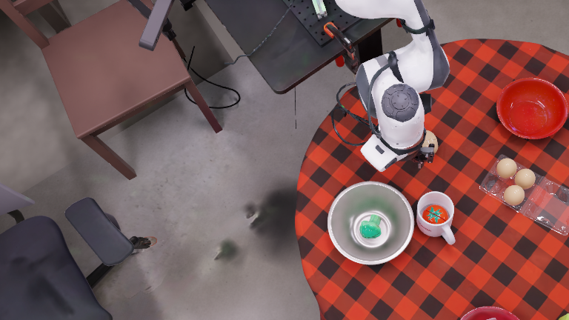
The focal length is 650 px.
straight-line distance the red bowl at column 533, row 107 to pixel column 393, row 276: 2 feet
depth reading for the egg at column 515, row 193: 5 feet
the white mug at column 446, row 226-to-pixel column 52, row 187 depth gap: 4 feet
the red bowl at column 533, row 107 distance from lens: 5 feet
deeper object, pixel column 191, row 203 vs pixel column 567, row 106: pixel column 191, row 203
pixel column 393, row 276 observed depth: 5 feet
